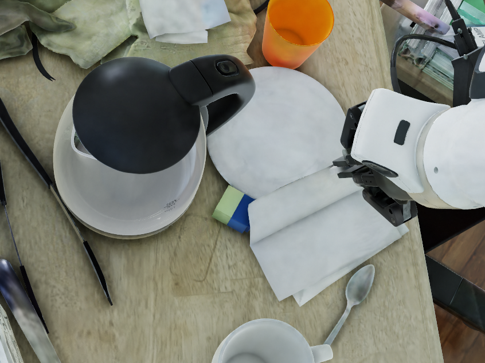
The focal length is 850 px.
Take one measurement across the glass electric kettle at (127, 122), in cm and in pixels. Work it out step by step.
True span ~ 14.6 cm
Opposite edges: (75, 92), (204, 167)
Span in pixels = sqrt((204 - 75)**2 + (167 - 92)**2) = 149 px
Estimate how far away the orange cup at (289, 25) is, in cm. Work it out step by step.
True span ~ 7.6 cm
Opposite edges: (264, 22), (331, 32)
Span in pixels = sqrt((331 - 264)**2 + (32 - 22)**2) = 68 px
Distance from the camera = focal length * true span / span in pixels = 850 * 7.6 / 68 = 95.0 cm
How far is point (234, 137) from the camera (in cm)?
98.7
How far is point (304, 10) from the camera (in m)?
1.009
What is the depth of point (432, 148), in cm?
69.6
